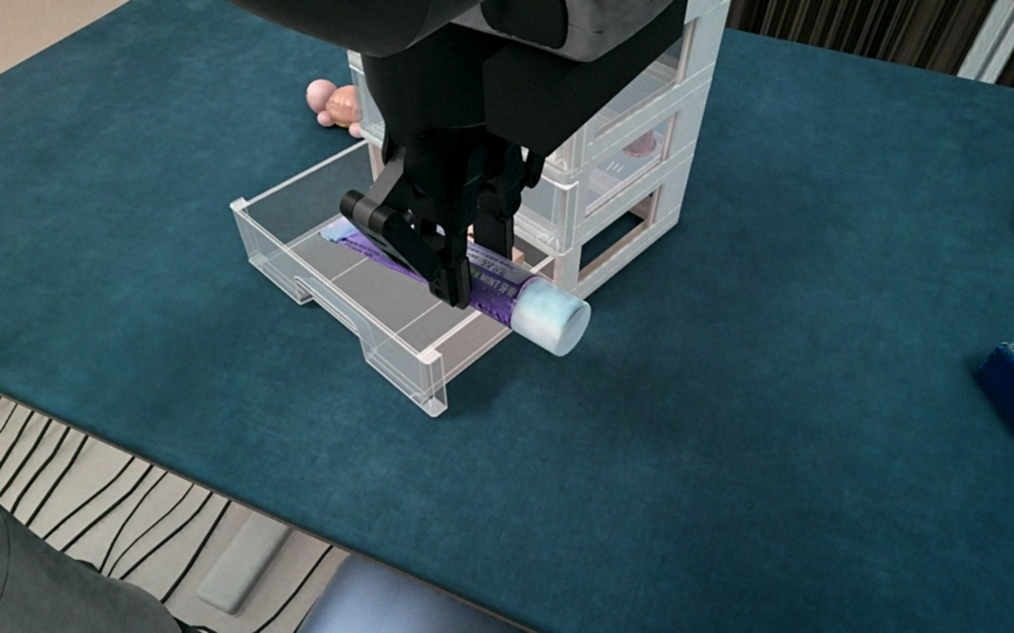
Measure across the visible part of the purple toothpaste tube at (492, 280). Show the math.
Actual span ≈ 3.2 cm
Edge pixels: (477, 310), (505, 257)
Span in the image = √((505 - 477)² + (310 - 257)²) = 60 px
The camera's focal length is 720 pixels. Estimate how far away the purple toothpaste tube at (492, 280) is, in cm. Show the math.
Distance from the camera = focal length · actual span / span in the image = 720 · 3.2 / 60 = 38.4 cm
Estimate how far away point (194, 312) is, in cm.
52.9
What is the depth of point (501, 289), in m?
0.372
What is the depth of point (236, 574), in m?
1.109
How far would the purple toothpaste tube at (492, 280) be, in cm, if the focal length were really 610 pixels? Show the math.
Distance from the camera = focal length · actual span / span in the image = 610 · 3.2 / 60 = 32.5 cm
